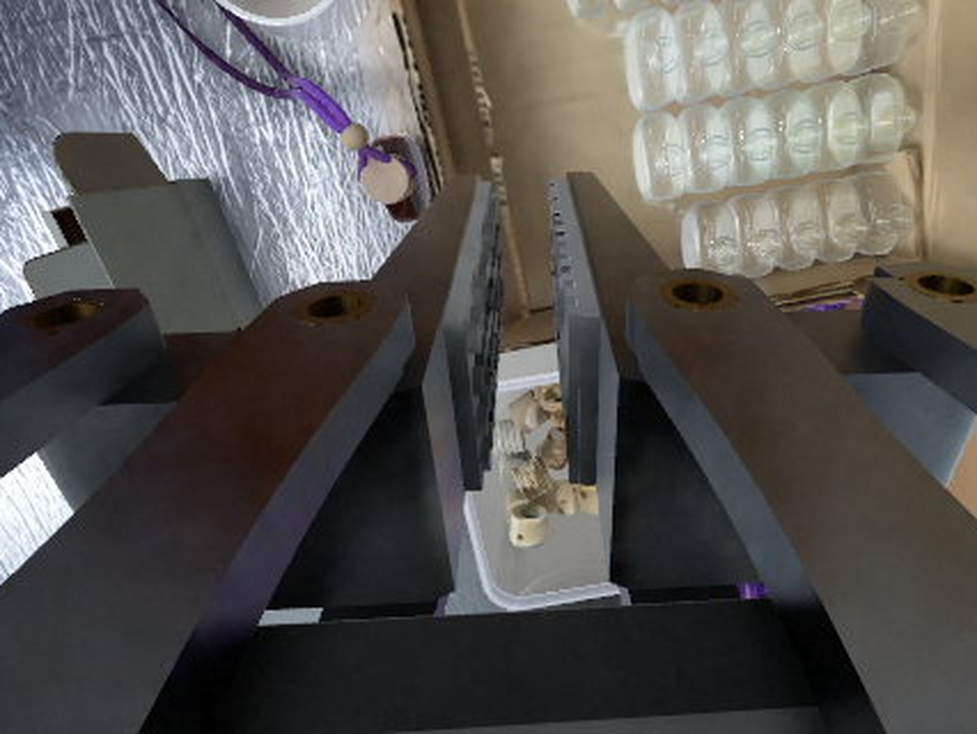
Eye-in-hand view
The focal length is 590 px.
The remaining forward travel before the fingers are even with the clear container at 698,223 is 16 cm.
To reach pixel 597,83, the hand has to go right.
With respect to the gripper tips, the lateral displacement of the clear container at 698,223 is 8 cm to the right.
Along where the gripper points, the separation between its tips and pixel 597,83 is 20 cm.
